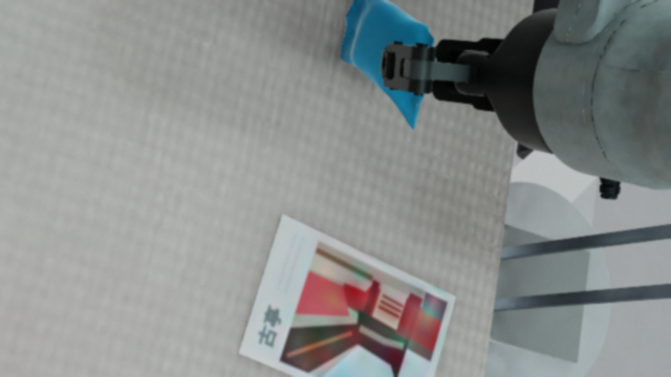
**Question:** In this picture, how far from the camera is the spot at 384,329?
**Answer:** 0.841 m

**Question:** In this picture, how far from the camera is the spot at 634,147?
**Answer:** 0.559 m

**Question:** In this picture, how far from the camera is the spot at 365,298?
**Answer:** 0.836 m

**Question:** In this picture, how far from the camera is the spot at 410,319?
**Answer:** 0.853 m

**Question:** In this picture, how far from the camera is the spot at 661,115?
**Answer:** 0.530 m

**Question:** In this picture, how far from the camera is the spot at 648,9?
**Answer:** 0.569 m

